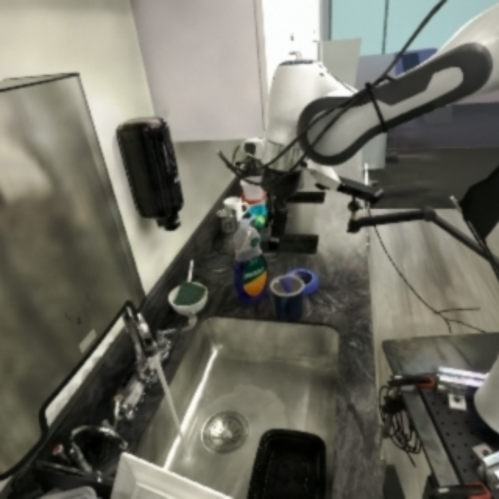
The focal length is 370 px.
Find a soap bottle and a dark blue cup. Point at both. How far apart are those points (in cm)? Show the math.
Soap bottle: pixel (253, 290), depth ≈ 111.5 cm
Dark blue cup: pixel (284, 286), depth ≈ 103.2 cm
Difference across the image ≈ 8.9 cm
Depth difference = 111.5 - 103.2 = 8.3 cm
Straight-line distance = √(difference across the image² + depth difference²) = √(8.9² + 8.3²) = 12.2 cm
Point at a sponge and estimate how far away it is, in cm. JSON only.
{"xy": [198, 292], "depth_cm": 112.0}
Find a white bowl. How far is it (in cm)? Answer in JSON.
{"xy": [197, 307], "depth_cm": 108.7}
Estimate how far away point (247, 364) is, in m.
1.126
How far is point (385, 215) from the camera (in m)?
1.047
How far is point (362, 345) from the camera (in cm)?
95.0
